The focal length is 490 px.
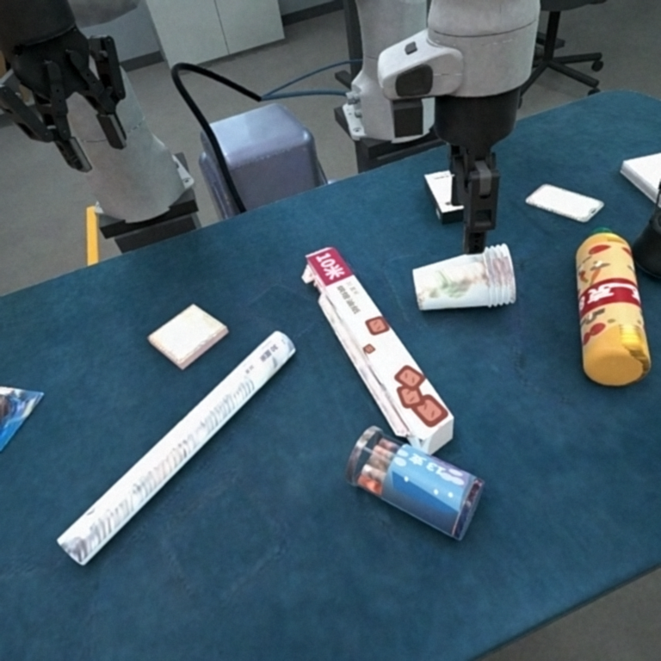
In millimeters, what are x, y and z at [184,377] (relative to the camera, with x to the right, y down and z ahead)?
(-183, 59, 617)

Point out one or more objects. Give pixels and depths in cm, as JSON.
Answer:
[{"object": "white card", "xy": [576, 211], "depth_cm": 72.2}, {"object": "yellow bottle", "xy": [598, 280], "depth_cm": 55.2}, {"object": "white paper cups", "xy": [481, 286], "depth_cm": 57.8}, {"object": "long white box", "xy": [391, 387], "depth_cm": 51.0}, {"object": "white roll", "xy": [138, 477], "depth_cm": 48.8}]

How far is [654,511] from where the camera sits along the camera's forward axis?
42.9 centimetres

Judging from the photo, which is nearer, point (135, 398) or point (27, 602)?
point (27, 602)

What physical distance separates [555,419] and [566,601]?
17.2 centimetres

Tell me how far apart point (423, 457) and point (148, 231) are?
0.661 m

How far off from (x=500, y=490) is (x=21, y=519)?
19.20 inches

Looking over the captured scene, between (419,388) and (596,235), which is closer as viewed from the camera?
(419,388)

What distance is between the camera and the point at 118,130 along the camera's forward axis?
53.8 cm

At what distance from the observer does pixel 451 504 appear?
40.8 cm

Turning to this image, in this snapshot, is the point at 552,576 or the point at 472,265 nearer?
the point at 552,576

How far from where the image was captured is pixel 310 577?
0.434m

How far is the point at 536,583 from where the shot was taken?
405 millimetres

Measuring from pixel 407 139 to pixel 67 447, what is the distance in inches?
29.32

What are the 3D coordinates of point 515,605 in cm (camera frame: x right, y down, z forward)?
(14.9, 22.2, 39.7)

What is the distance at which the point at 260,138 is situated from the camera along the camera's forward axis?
3.226 ft

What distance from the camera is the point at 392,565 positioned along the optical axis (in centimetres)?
43.1

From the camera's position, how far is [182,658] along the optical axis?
1.329ft
